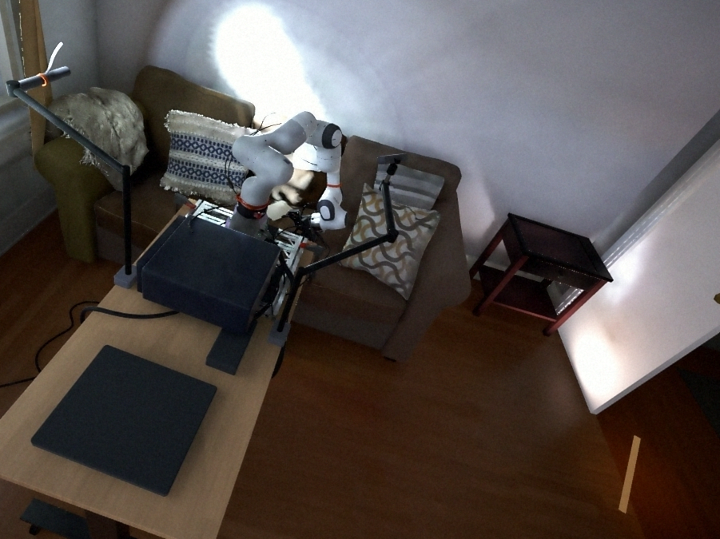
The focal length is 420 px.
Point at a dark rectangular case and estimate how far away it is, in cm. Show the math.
Pixel: (205, 263)
Opposite edges: (148, 249), (265, 292)
Span in pixels = √((265 - 148)² + (292 - 249)²) = 125 px
True span ≈ 40.3 cm
Depth = focal length × true span / span in pixels = 420 × 40.3 / 125 = 135.4 cm
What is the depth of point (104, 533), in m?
1.262
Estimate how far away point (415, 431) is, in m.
2.111
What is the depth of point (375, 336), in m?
2.292
